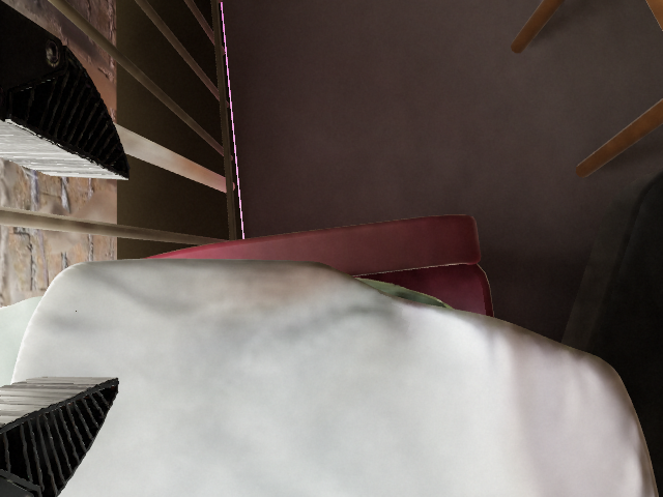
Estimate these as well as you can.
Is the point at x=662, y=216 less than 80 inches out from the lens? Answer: Yes.
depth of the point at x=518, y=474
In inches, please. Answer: 8.0 inches.
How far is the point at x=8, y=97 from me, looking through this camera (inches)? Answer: 4.9 inches.
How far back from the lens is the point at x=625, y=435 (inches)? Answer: 8.0 inches.
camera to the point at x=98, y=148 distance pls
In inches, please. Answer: 6.6 inches.
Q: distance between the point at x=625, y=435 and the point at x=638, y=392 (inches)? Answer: 27.2 inches.
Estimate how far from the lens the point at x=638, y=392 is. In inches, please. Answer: 31.5 inches.
